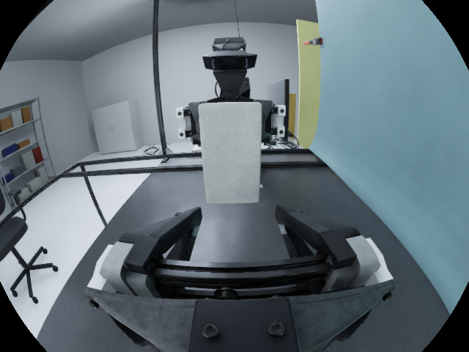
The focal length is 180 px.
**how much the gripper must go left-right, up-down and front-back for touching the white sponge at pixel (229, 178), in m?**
0.008 m to the left, 0.014 m up and 0.033 m forward.

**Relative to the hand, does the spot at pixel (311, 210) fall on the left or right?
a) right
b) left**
a)

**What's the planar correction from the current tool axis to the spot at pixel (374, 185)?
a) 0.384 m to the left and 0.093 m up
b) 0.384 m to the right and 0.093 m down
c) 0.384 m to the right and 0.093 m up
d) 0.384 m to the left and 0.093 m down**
b)

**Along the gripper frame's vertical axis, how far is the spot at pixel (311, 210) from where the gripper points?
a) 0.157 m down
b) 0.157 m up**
a)

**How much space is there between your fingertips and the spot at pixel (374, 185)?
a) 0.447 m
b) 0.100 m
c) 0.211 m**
a)

